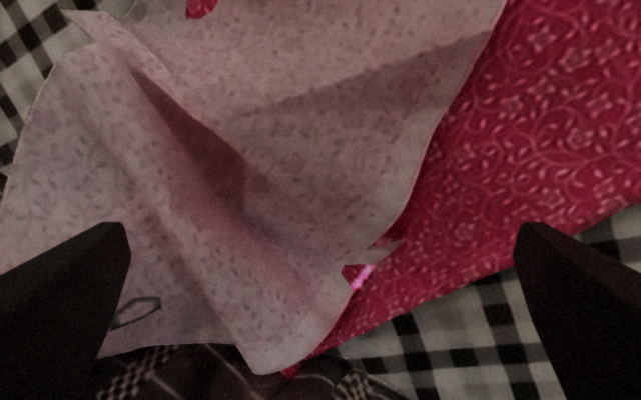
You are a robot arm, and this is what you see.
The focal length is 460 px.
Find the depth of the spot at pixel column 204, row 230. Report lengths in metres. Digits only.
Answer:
0.163
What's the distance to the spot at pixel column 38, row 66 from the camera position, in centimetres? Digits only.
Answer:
22.8
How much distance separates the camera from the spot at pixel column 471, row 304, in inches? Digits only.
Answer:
7.8
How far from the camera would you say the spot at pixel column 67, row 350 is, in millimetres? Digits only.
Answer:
81
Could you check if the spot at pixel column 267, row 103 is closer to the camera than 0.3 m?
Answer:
Yes
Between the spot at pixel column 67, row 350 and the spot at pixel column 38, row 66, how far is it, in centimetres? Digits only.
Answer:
19.7
